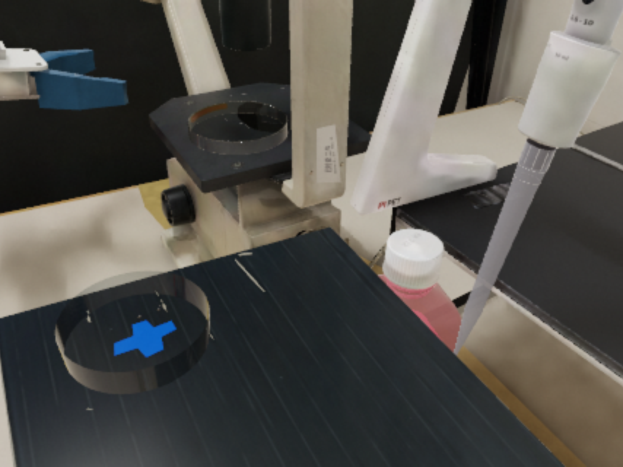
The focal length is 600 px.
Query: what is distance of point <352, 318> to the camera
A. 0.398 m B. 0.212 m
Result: A
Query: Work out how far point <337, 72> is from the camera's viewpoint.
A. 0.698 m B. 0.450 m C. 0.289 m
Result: B
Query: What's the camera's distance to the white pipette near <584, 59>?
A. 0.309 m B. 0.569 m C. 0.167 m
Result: A
